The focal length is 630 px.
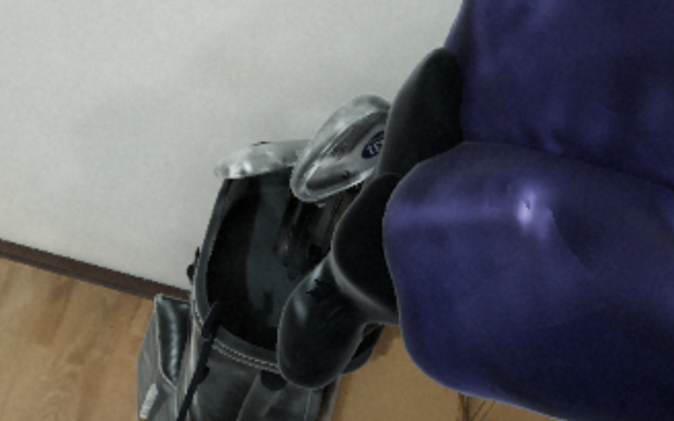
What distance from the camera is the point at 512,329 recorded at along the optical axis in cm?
22.9

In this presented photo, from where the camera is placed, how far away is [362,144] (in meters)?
0.400

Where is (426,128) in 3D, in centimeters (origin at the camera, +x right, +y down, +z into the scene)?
(4.3, -4.0, 30.6)

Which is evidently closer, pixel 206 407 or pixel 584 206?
pixel 584 206

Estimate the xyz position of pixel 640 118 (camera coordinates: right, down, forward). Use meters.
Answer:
(0.105, -0.033, 0.226)

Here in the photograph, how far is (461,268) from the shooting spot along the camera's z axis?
10.22 inches

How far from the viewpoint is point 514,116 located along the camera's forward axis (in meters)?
0.267

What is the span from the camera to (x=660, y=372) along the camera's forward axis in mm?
196

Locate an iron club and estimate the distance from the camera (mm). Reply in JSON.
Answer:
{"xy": [288, 157], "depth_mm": 400}

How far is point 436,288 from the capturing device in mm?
277

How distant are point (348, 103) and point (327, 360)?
0.164 meters

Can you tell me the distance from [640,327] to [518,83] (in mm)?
109

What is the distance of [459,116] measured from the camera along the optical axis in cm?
30.6

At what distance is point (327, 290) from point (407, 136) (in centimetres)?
12.2

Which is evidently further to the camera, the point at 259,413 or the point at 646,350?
the point at 259,413

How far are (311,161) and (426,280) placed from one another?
130 millimetres

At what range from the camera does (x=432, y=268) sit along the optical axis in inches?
10.81

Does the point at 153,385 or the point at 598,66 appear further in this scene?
the point at 153,385
